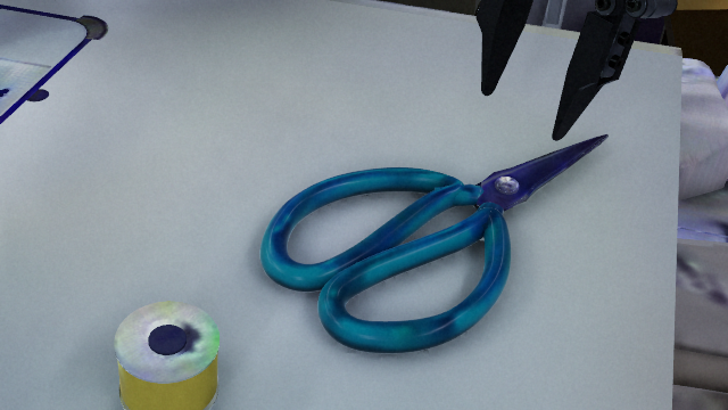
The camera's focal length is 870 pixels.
Prompt: Which of the teal handled scissors at pixel (519, 187) and the yellowish thread spool at pixel (171, 374) is the camera farther from? Use a full sentence.
Response: Of the teal handled scissors at pixel (519, 187) and the yellowish thread spool at pixel (171, 374), the one with the larger depth is the teal handled scissors.

Prompt: So which is further, the surface at (19, 83) or the surface at (490, 47)? Use a full sentence.
Response: In terms of distance to the camera, between the surface at (19, 83) and the surface at (490, 47) the larger belongs to the surface at (19, 83).

Prompt: Does the camera see the surface at (718, 163) from a shorter distance than the surface at (427, 251)?
Response: nope

Prompt: From the teal handled scissors at pixel (519, 187), how far is the surface at (427, 251)? (in m) Use a full sentence.
Response: Going straight from the teal handled scissors at pixel (519, 187) to the surface at (427, 251) covers 0.068 metres.

